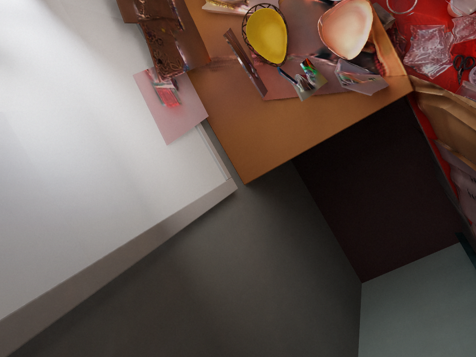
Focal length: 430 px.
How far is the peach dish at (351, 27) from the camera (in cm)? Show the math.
True span ≈ 15.6 cm
Edges: (331, 8), (365, 42)
Span in the image = sqrt((365 - 331)^2 + (42 - 8)^2) = 48 px
Distance = focal length * true span / span in the image = 430 * 15.6 / 48 = 139.8 cm
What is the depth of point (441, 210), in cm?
225.3
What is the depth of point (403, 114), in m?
2.23
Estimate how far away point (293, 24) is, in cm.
145.0
